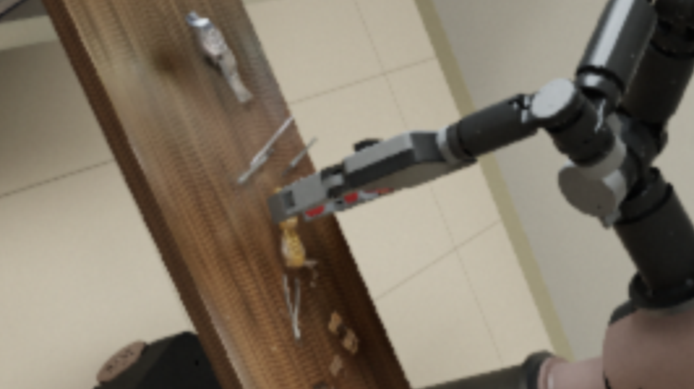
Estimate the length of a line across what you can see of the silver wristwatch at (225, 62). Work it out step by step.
Physical size: about 13.4 cm
Opposite edges: (192, 13), (249, 98)
Apparent size = sqrt((249 - 192)^2 + (98 - 13)^2) = 102 px
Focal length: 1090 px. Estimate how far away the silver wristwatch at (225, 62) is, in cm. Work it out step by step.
Depth = focal length * physical size / apparent size = 1090 * 13.4 / 102 = 143.2 cm
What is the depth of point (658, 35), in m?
1.37
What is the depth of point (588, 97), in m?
1.29
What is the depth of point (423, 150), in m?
1.29
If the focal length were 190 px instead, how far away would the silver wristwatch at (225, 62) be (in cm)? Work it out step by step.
Depth = focal length * physical size / apparent size = 190 * 13.4 / 102 = 25.0 cm
